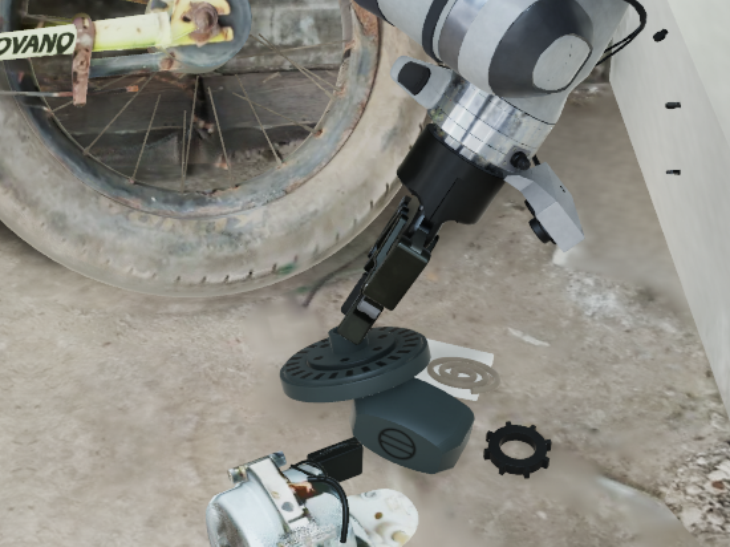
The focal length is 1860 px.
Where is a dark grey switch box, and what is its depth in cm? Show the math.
Position in the image: (414, 413)
Opposite edges: (361, 398), (464, 449)
Span in the image = √((464 − 361)² + (449 − 398)²) = 115 px
Real span ≈ 8.8 cm
Depth = focal length × real span ÷ span in the image = 1860 × 8.8 ÷ 115 = 142.3 cm
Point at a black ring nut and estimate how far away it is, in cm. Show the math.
Position in the image: (498, 437)
Opposite edges: (488, 445), (546, 454)
Span in the image = √((546 − 488)² + (454 − 445)²) = 59 px
Real span ≈ 4.5 cm
Depth = focal length × real span ÷ span in the image = 1860 × 4.5 ÷ 59 = 141.9 cm
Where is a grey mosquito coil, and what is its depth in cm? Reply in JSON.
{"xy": [470, 367], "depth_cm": 149.6}
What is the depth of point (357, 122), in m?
1.614
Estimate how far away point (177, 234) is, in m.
1.556
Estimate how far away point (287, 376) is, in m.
1.475
